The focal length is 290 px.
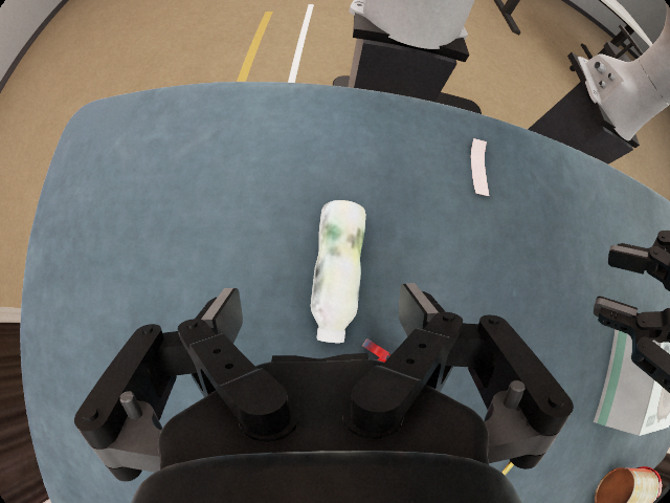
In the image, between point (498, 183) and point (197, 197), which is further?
point (498, 183)

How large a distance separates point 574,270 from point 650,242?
0.317m

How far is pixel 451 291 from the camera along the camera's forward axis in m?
0.260

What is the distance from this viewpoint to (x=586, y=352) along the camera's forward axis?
260mm

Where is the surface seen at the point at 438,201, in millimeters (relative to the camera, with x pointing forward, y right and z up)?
(277, 106, 51)

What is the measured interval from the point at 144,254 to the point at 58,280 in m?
0.144

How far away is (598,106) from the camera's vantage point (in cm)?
34.2

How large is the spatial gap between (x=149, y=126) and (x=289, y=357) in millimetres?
332

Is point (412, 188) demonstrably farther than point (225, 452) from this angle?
Yes

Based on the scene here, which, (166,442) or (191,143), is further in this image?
(191,143)

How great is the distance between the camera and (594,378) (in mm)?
254

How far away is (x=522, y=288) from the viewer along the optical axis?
0.268 meters

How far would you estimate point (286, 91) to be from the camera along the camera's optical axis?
0.947 ft

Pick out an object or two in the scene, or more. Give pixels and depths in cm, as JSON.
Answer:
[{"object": "white bottle", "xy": [332, 253], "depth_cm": 22.2}, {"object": "white strip", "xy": [482, 187], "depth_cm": 28.2}]

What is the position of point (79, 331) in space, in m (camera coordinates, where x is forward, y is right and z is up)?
(0.218, -0.285, -0.089)

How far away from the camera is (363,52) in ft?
1.102

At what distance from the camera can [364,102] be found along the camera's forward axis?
0.293m

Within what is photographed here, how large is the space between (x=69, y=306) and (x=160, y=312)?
13.7 cm
